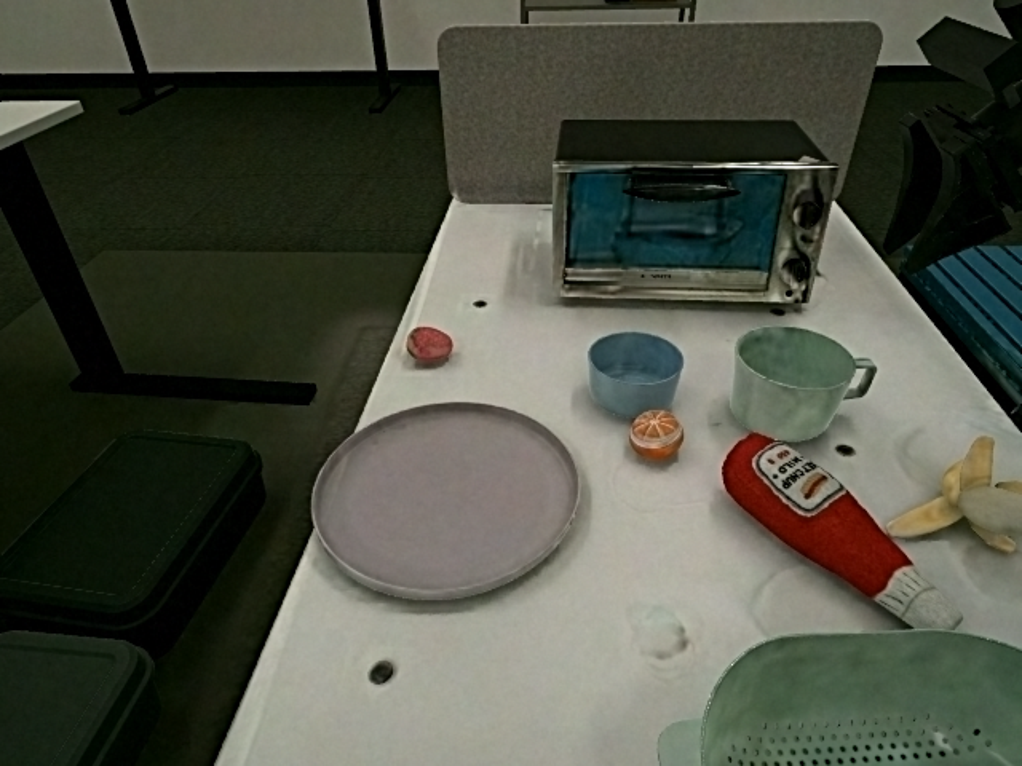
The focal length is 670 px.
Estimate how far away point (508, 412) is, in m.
0.788
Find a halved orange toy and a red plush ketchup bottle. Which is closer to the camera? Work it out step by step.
Halved orange toy: at (647, 438), depth ~ 71.9 cm
Red plush ketchup bottle: at (764, 481), depth ~ 62.4 cm
Depths: 62.4 < 71.9
Closer: red plush ketchup bottle
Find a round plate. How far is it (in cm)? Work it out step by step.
Position in the image: (436, 501)
Edges: (311, 501), (579, 501)
Size in pixels = 579 - 311 = 268 px
Real size ~ 27.4 cm
Distance from the camera = focal length * real size / size in pixels = 670 * 27.4 / 268 = 68.5 cm
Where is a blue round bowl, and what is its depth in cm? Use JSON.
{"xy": [644, 367], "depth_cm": 86.4}
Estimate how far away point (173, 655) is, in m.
1.200
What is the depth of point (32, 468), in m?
1.606
